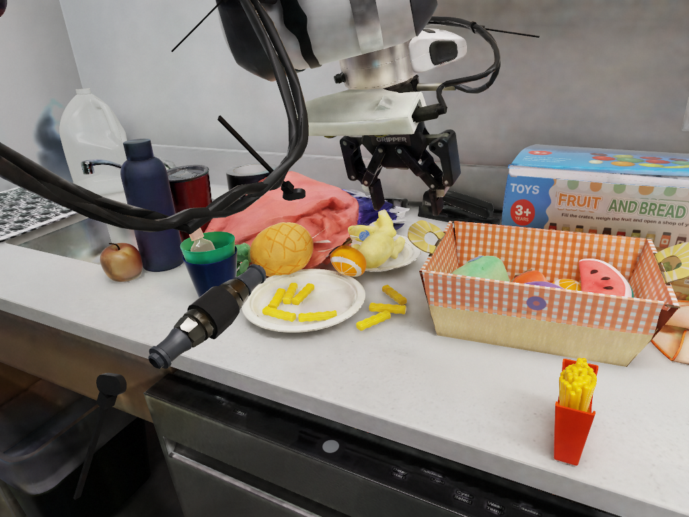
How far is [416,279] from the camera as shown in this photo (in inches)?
31.20

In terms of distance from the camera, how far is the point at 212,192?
1.298m

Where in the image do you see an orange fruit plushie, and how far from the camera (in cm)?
(340, 256), 74.5 cm

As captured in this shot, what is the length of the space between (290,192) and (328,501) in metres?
0.449

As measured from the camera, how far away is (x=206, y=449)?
25.85 inches

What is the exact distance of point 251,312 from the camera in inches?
27.12

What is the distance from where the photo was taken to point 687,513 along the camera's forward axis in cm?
40.2

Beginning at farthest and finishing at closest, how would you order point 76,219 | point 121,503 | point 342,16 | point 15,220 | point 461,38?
point 121,503 > point 76,219 > point 15,220 > point 461,38 > point 342,16

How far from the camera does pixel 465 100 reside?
972 millimetres

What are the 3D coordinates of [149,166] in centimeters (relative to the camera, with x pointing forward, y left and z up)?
(80.5, 31.5, 14.9)

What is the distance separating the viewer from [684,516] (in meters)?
0.402

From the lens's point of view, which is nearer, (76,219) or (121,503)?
(76,219)

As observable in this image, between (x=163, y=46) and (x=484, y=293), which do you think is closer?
(x=484, y=293)

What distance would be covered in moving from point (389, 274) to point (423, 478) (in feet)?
1.174

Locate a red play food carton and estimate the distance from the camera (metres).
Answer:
[576, 437], 0.431 metres

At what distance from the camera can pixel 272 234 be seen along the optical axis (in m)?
0.769

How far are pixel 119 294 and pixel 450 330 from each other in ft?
1.734

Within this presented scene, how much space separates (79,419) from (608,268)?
4.149ft

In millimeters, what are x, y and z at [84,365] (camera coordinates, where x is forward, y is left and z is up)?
(820, 429, -176)
